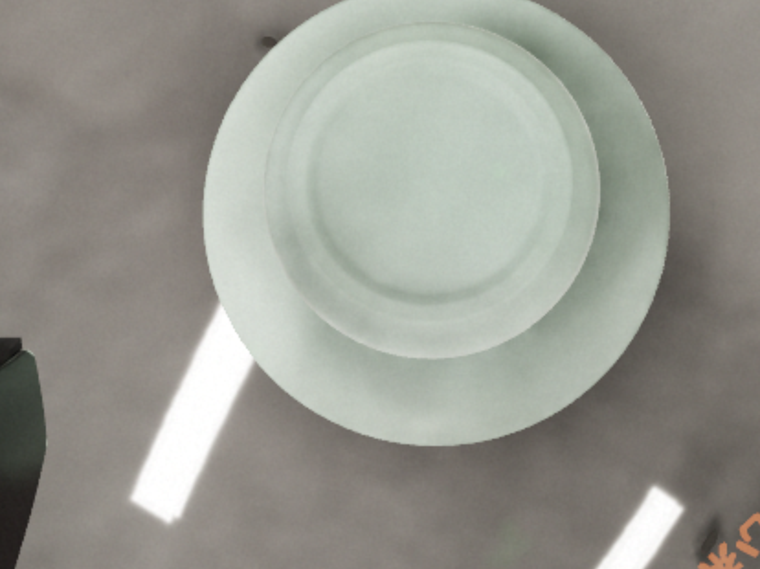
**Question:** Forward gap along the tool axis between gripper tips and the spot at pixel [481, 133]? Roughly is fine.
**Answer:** 1 inch

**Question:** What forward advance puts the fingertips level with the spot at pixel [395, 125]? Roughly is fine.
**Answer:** 1 inch

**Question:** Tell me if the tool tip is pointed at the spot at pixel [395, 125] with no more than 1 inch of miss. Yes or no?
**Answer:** Yes

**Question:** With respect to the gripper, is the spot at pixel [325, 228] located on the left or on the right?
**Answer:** Left

